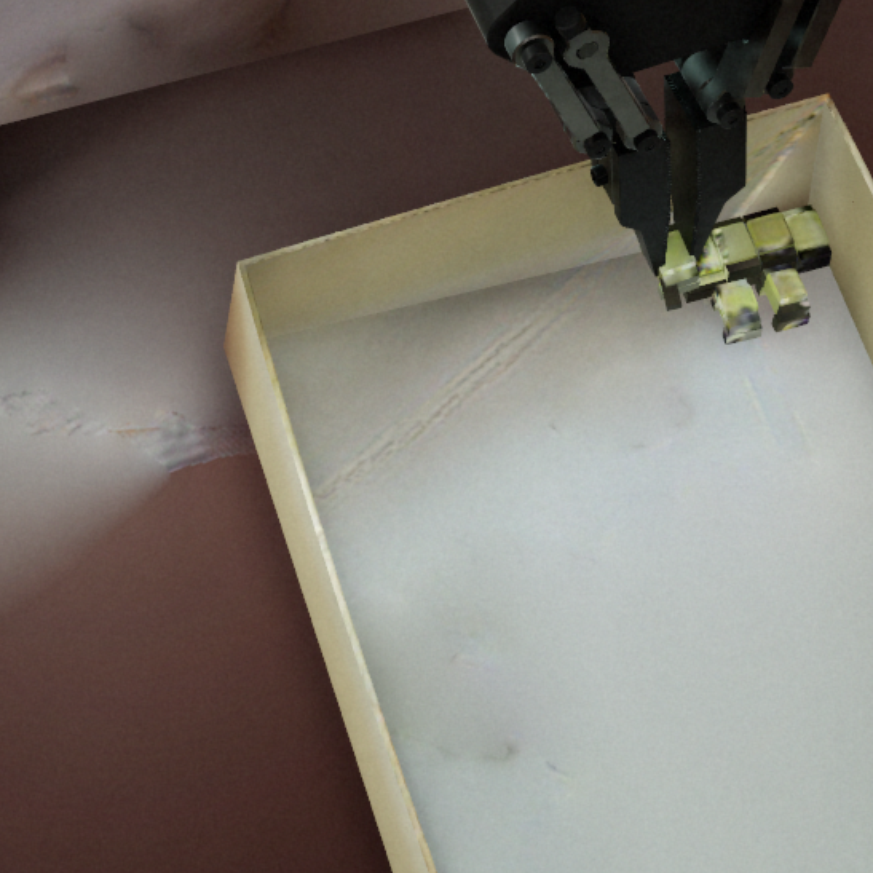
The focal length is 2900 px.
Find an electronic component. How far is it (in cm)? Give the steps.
Location: (679, 268)
Edges: (679, 231), (679, 307)
Size in the image = 307 - 231 = 76 px
Real size ~ 2.0 cm
Depth = focal length * real size / size in the image = 2900 * 2.0 / 76 = 76.3 cm
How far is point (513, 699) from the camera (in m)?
0.726
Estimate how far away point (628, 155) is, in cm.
69.3
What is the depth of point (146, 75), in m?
0.829
